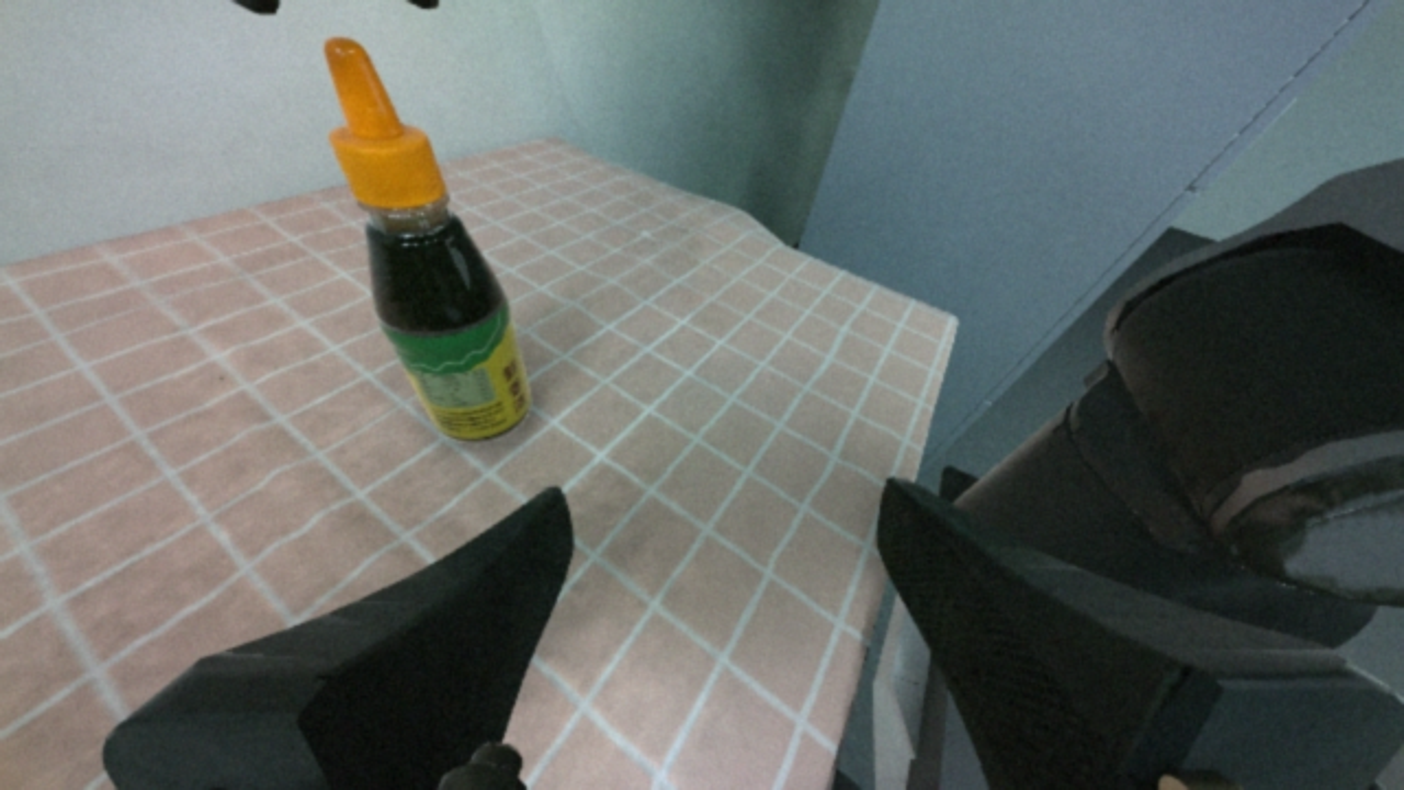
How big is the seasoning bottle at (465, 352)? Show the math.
Real size ≈ 12.7 cm
Edges: (386, 208), (510, 432)
Apparent size = sqrt((510 - 386)^2 + (432 - 208)^2) = 256 px
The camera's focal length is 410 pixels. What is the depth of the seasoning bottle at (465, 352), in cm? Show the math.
Distance from the camera = focal length * real size / apparent size = 410 * 12.7 / 256 = 20.3 cm
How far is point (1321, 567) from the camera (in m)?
0.102
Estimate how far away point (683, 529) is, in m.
0.225
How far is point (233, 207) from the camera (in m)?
0.367
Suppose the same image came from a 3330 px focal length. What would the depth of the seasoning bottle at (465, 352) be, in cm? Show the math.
Distance from the camera = focal length * real size / apparent size = 3330 * 12.7 / 256 = 165.2 cm
